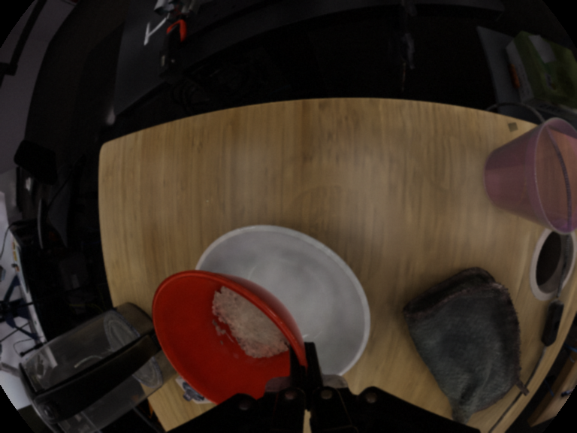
[INFO] camera depth of the spot at pixel (391, 305): 0.188 m
[INFO] closer to viewer the grey cloth at (444, 324) vs the carton at (522, 101): The grey cloth
[INFO] d(the carton at (522, 101), the spot at pixel (308, 367)): 1.340 m
[INFO] the orange bowl at (191, 319) ↔ the white grains at (266, 338) distance: 0.060 m
[INFO] the clear glass kettle at (130, 355) depth value: 0.178 m
[INFO] depth at the white grains at (266, 338): 0.146 m
